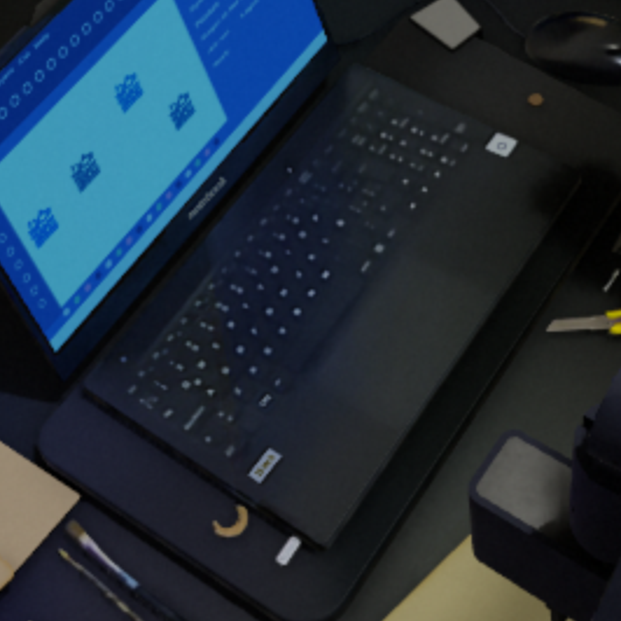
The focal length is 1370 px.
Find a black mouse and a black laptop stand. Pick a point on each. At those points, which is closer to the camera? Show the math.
Black mouse: at (605, 40), depth ≈ 116.3 cm
Black laptop stand: at (78, 433), depth ≈ 102.7 cm
Compare the depths: 102.7 < 116.3
Closer: black laptop stand
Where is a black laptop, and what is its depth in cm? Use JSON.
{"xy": [278, 372], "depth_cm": 101.8}
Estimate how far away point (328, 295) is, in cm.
105.3
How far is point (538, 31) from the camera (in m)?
1.193
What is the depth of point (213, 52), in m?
1.087
